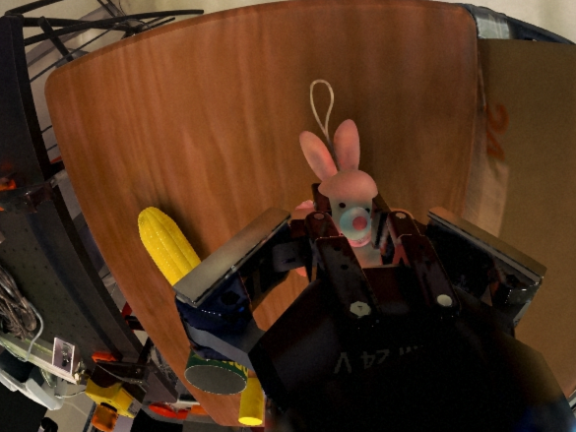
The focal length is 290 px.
Please report the distance between the lens and the pink toy at (x=348, y=200). Use metres.

0.142 m

Compare the depth of the clamp at (x=9, y=194) and point (x=28, y=24). Which is farther?

point (x=28, y=24)

Can you tell how far the yellow corn toy at (x=158, y=231) is from the camera? Use metres.

0.202 m

the camera and point (x=118, y=164) less than 0.3 m apart?

yes

If I'm looking through this camera, how far away is point (x=484, y=47)? Use metres.

0.161 m

